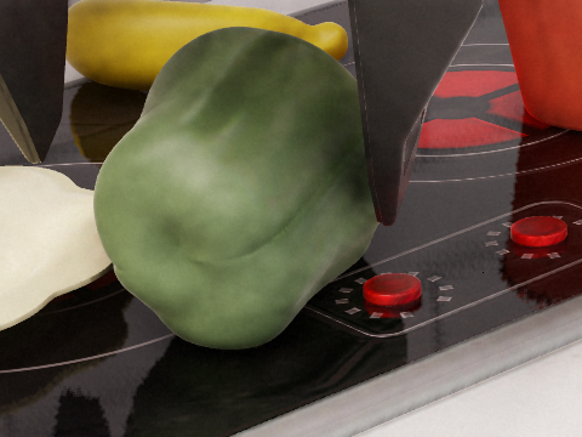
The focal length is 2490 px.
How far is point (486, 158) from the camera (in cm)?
52.1
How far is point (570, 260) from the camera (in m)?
0.466
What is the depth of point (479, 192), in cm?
50.3
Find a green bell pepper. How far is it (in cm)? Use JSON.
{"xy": [180, 213], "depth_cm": 43.1}
